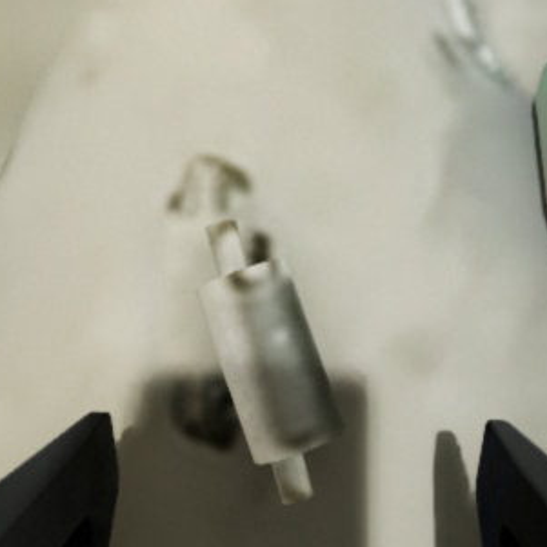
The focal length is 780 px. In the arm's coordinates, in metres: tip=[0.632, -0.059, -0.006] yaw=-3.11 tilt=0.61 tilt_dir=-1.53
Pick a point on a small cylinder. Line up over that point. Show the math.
Small cylinder: at (268, 337)
Going straight down, the gripper lands at: (298, 435)
Gap right in the image ≈ -0.005 m
Gap up in the image ≈ 0.016 m
Image right, in the arm's axes = (cos(yaw), sin(yaw)) = (cos(-3.11), sin(-3.11)) = (-1.000, -0.032)
Image up, in the arm's axes = (-sin(yaw), cos(yaw)) = (0.032, -1.000)
Move = gap right × image right + gap up × image up = -0.005 × (-1.000, -0.032) + 0.016 × (0.032, -1.000) = (0.006, -0.016) m
New position = tip + move = (0.632, -0.059) + (0.006, -0.016) = (0.638, -0.075) m
Distance to move = √(0.006² + (-0.016)²) = 0.017 m
Already lined up (within 0.02 m)? 0.017 < 0.02, so yes
